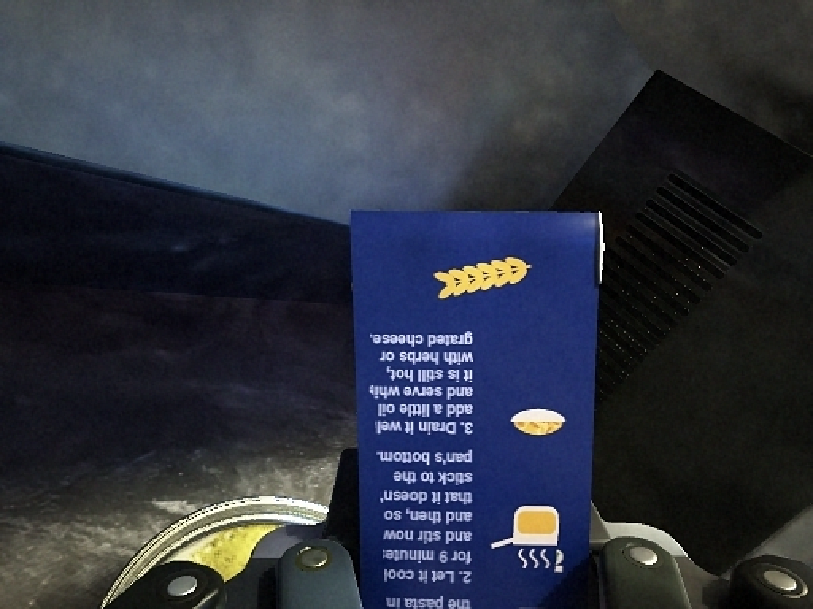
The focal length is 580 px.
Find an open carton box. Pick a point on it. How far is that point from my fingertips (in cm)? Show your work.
Where the fingertips would meet: pixel (451, 483), depth ≈ 13.9 cm
Open carton box: pixel (491, 498), depth ≈ 9.7 cm
Forward = object depth - fingertip depth = 9.7 - 13.9 = -4.2 cm
Right of the fingertips ≈ 0.3 cm
Down from the fingertips ≈ -1.0 cm
Distance = √(forward² + right² + down²) = √((-4.2)² + 0.3² + (-1.0)²) = 4.3 cm
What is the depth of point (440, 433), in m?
0.098
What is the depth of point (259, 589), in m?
0.093
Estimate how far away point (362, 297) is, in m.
0.099
